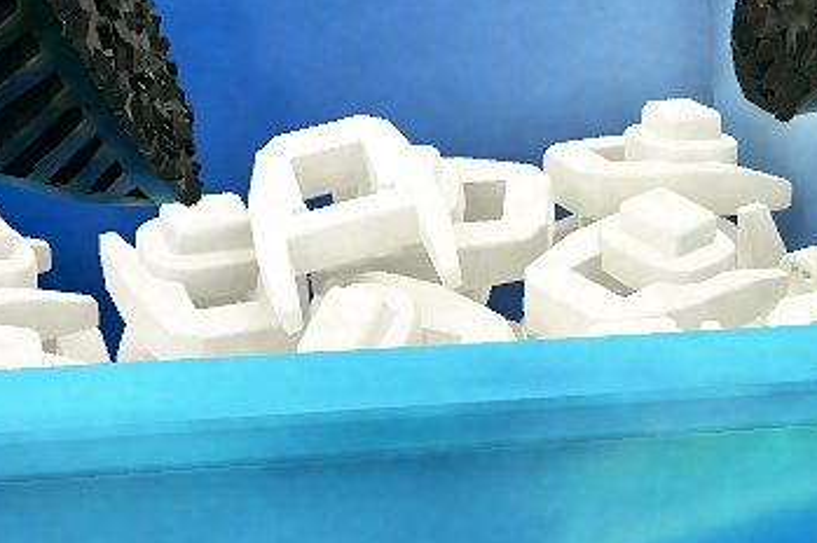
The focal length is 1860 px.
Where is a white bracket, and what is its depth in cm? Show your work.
Location: (324, 153)
Edges: (255, 242), (439, 191)
Apparent size = √((439 - 255)² + (242 - 191)²) = 191 px
Physical size ≈ 2.2 cm
Depth = focal length · physical size / apparent size = 1860 · 2.2 / 191 = 21.4 cm
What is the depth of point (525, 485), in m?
0.15
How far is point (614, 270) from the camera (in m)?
0.23
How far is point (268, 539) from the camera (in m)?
0.15
